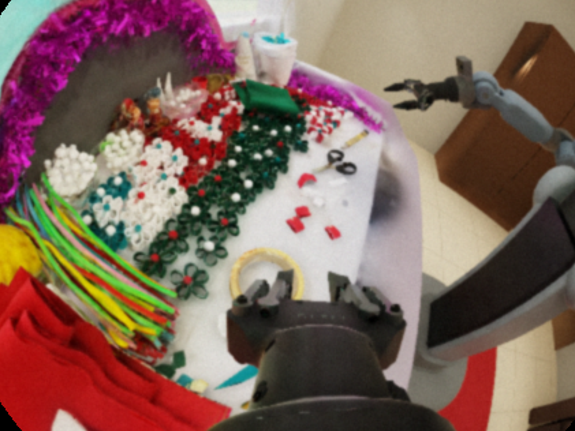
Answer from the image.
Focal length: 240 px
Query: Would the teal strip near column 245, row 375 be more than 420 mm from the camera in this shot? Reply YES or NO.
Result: NO
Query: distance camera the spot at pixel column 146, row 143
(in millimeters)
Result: 362
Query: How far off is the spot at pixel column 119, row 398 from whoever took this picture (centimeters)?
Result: 14
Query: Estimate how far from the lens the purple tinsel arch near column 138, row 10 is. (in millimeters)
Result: 212
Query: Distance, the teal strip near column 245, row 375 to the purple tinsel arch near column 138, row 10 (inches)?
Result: 20
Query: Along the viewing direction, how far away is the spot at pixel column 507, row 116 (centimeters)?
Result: 41
